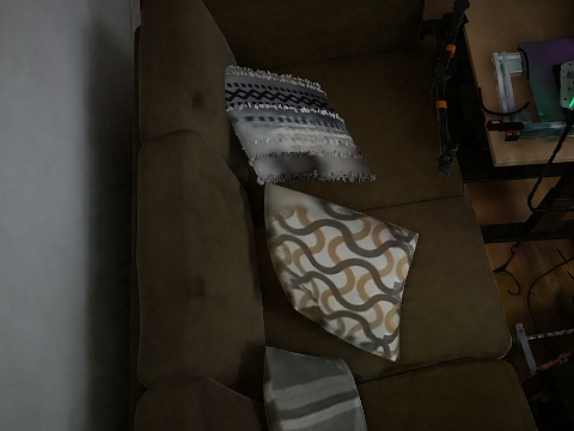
Operator: The point at (299, 23) vs the patterned cushion at (322, 247): is the first one nearer the camera?
Robot: no
Operator: please estimate depth for the point at (466, 141)
Robot: About 2.3 m from the camera.
Operator: The fringed pillow at (298, 147) — depth?
Robot: It's roughly 1.7 m from the lens.
